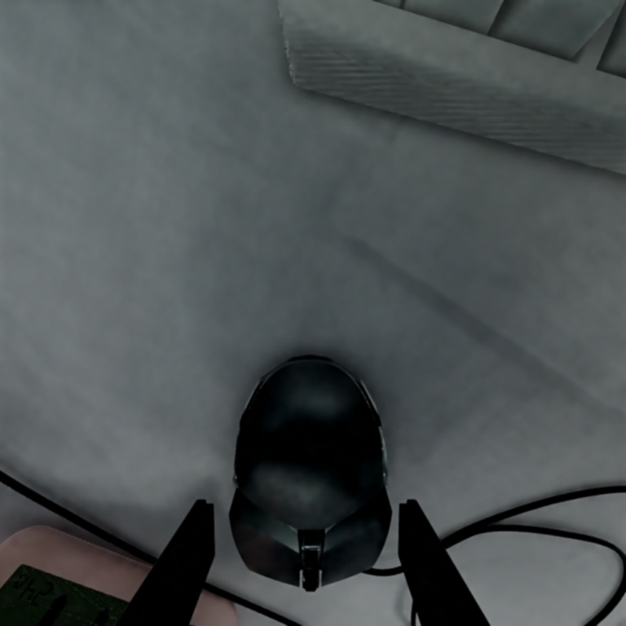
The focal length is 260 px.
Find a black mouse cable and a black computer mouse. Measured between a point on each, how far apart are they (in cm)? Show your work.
Black mouse cable: at (451, 541), depth ~ 14.1 cm
Black computer mouse: at (337, 491), depth ~ 8.9 cm
Difference across the image ~ 9.3 cm
Depth difference = 14.1 - 8.9 = 5.2 cm
Total distance = sqrt(difference across the image**2 + depth difference**2) = sqrt(9.3**2 + 5.2**2) = 10.7 cm
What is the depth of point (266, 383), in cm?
9.5
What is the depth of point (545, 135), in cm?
7.2
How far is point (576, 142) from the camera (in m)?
0.071
